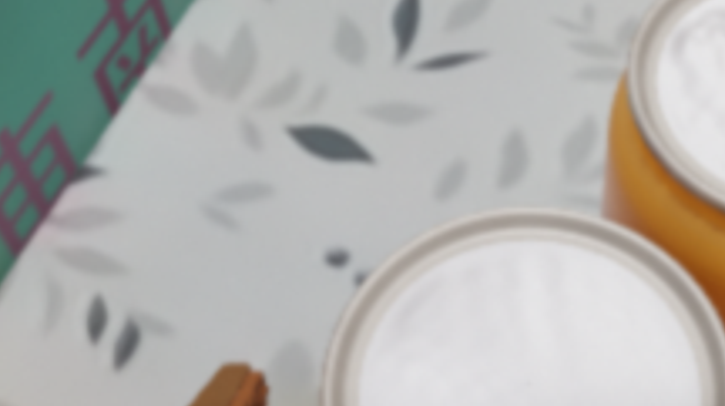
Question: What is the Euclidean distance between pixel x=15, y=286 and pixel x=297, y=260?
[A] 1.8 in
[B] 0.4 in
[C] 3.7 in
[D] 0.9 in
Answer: [C]

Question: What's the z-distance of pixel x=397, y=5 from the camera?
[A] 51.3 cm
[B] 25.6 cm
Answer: [A]

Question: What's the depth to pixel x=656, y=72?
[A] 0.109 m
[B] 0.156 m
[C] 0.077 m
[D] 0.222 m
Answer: [D]

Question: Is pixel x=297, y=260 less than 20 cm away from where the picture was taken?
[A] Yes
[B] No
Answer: [B]

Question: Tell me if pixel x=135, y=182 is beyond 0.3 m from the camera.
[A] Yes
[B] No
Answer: [A]

